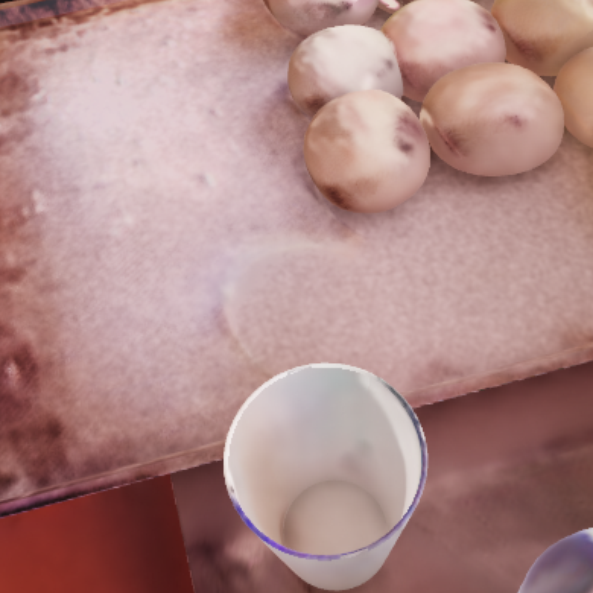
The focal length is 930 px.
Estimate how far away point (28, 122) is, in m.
0.585
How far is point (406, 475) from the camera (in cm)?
39.7
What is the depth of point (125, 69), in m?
0.605
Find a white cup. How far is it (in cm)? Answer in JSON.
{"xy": [362, 476], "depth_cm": 45.2}
